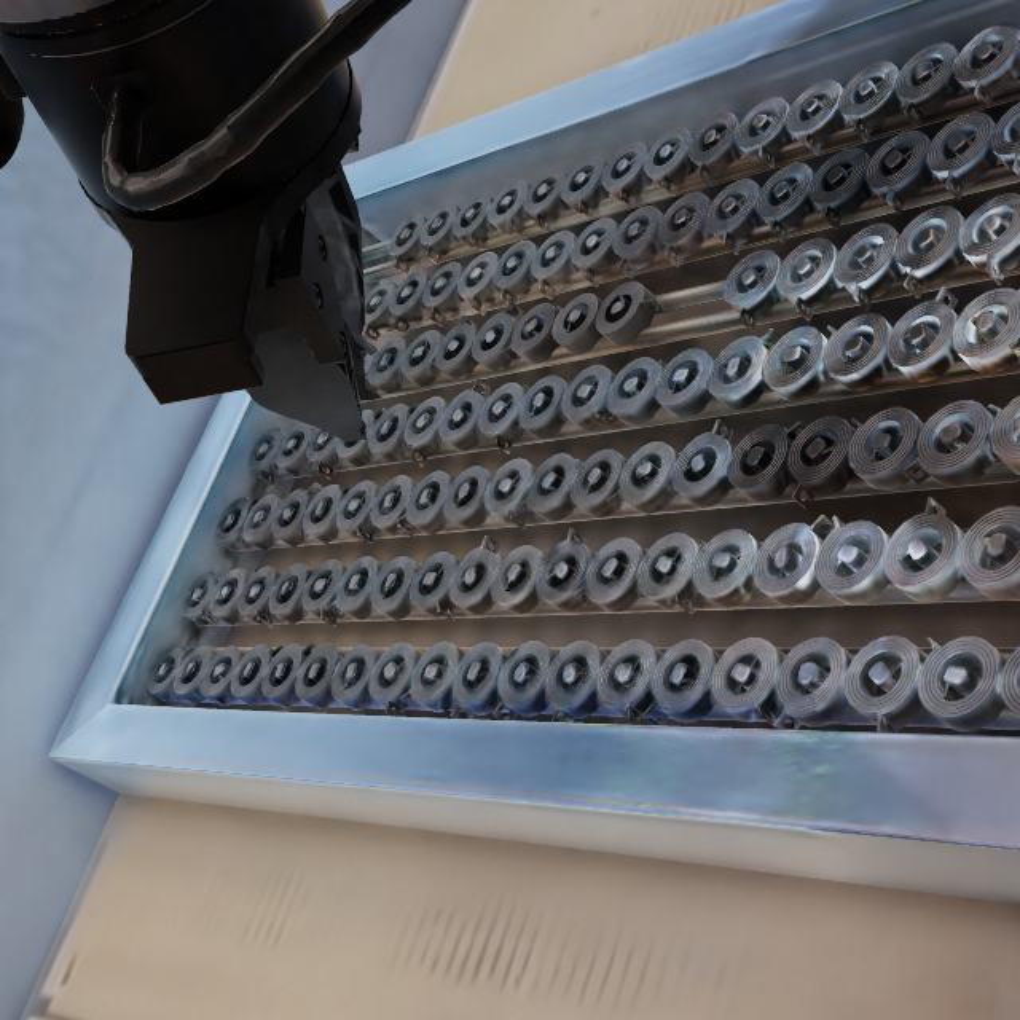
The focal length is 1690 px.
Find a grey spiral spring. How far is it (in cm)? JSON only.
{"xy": [623, 322], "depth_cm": 56.6}
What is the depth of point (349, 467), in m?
0.67
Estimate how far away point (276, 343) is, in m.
0.40
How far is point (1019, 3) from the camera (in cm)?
51.0
